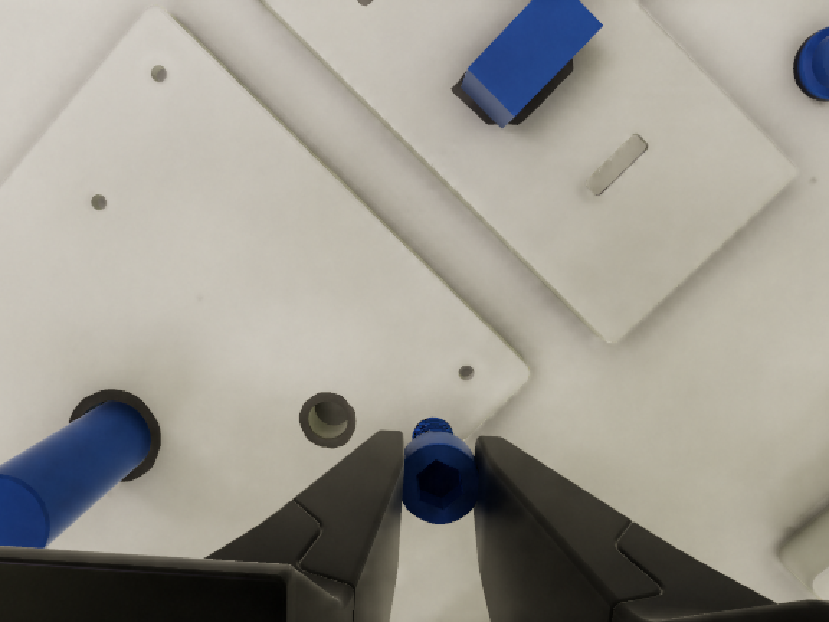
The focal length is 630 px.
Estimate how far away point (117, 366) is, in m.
0.142
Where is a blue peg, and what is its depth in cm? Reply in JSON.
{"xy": [68, 480], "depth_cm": 11.2}
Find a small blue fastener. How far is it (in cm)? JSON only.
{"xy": [431, 455], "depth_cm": 9.8}
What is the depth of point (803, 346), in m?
0.140
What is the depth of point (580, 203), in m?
0.130
